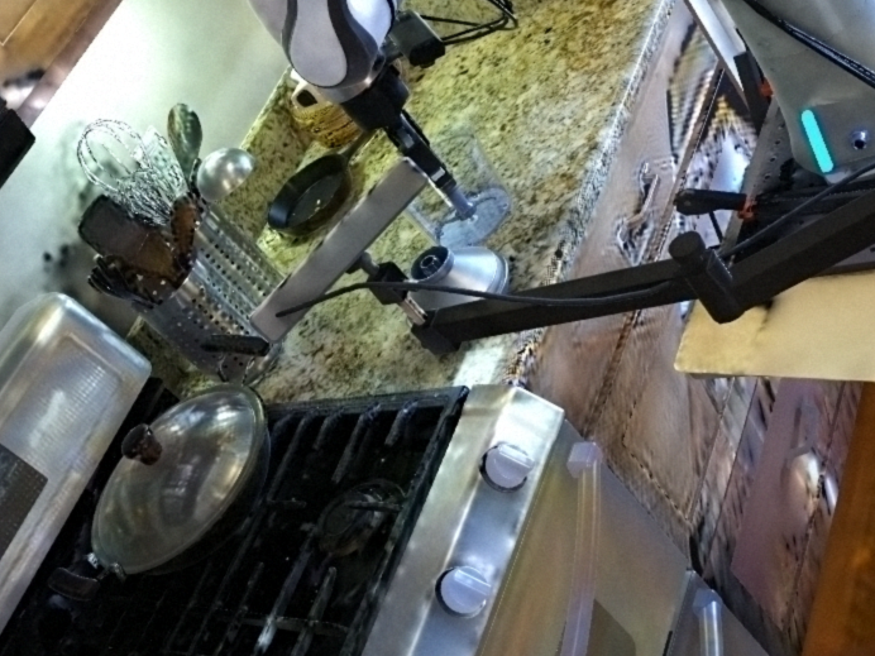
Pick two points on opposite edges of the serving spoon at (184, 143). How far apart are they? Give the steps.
Physical span ≈ 10.7 cm
Opposite edges: (184, 103), (184, 176)
Span in the image = 176 − 103 = 73 px
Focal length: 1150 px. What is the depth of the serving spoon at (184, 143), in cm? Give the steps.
Depth = focal length × physical span ÷ span in the image = 1150 × 10.7 ÷ 73 = 168.6 cm
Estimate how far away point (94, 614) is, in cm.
146.6
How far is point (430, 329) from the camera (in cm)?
91.2
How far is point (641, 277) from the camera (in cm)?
76.6
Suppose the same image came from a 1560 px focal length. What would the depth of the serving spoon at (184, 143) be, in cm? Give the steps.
Depth = focal length × physical span ÷ span in the image = 1560 × 10.7 ÷ 73 = 228.7 cm
